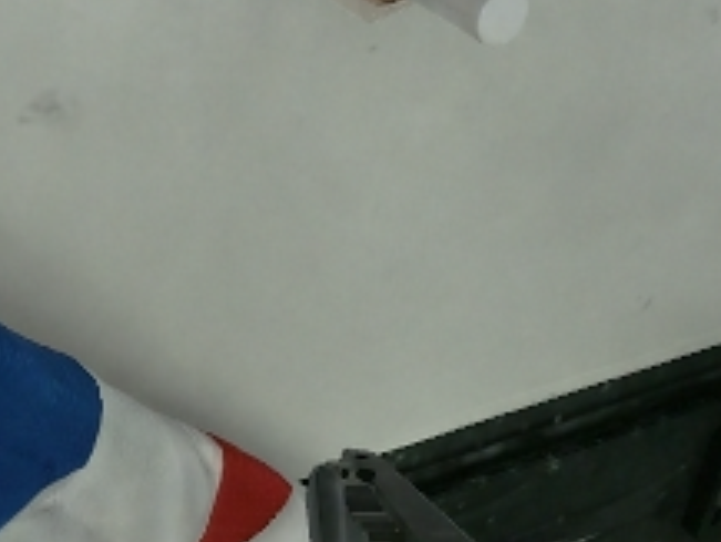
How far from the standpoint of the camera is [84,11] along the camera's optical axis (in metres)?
0.33

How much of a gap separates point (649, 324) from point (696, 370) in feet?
0.27

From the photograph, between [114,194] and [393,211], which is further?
[393,211]

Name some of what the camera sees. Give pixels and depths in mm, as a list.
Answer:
- white cylinder [493,11]: 314 mm

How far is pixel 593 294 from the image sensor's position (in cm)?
51.5

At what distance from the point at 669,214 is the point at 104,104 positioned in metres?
0.26

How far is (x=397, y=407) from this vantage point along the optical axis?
19.08 inches

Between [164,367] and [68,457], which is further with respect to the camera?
[164,367]

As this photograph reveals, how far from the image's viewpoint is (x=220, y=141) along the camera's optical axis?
0.37 metres

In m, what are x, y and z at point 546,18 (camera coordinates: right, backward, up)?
(0.059, -0.422, 0.081)

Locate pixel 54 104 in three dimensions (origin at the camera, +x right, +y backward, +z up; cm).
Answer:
(-8.2, -33.6, 4.5)

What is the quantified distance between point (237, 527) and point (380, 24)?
168 millimetres

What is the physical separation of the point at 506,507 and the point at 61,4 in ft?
1.05

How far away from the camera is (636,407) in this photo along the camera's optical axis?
597 mm

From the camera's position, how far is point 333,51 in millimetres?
380

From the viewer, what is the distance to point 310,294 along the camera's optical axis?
427 mm

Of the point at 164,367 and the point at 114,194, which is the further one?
the point at 164,367

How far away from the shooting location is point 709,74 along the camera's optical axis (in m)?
0.48
